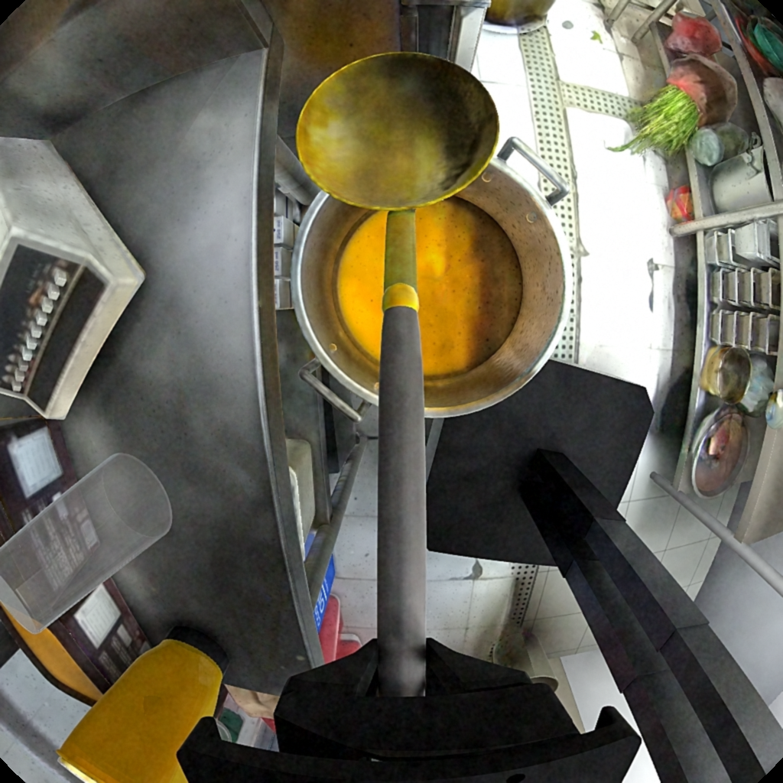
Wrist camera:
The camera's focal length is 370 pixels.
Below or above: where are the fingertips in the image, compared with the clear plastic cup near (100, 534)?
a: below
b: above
a: below
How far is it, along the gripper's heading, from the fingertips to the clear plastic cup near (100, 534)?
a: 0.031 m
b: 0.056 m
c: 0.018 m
b: 0.056 m
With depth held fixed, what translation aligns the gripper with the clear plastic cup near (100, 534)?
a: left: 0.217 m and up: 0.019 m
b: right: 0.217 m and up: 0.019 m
a: left: 0.217 m and up: 0.019 m
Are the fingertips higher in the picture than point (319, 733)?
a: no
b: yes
b: yes
